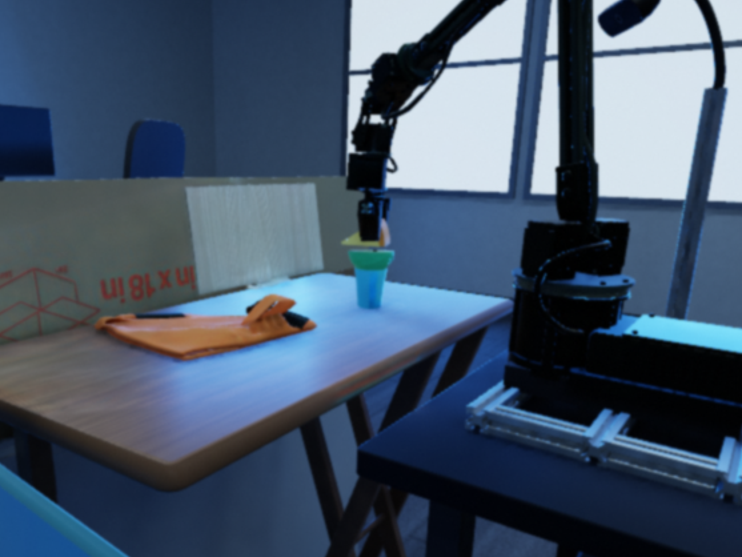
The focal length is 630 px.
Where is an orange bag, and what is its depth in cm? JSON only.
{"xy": [164, 329], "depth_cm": 65.5}
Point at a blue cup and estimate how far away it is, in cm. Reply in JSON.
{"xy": [371, 287], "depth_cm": 82.0}
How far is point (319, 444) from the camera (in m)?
0.951
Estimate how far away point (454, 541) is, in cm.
45.9
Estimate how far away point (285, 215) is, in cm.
102.5
